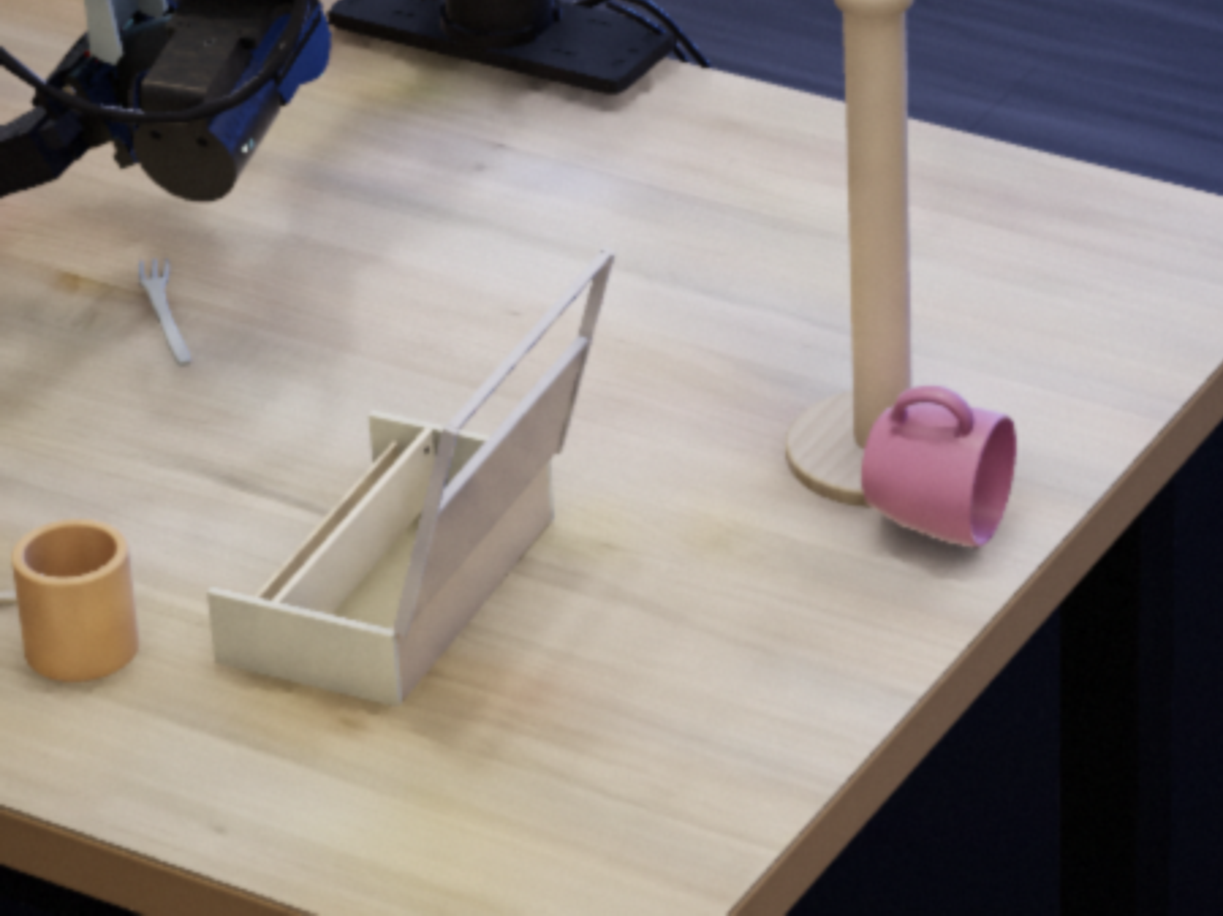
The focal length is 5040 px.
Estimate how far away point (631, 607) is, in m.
2.460
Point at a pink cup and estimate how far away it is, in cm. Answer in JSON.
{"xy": [925, 447], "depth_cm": 246.0}
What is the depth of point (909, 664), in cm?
241.2
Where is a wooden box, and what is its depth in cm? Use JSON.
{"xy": [376, 629], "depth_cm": 238.0}
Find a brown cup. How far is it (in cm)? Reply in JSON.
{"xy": [55, 569], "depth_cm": 244.6}
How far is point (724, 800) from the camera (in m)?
2.327
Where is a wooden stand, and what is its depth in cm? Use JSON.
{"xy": [879, 55], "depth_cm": 242.4}
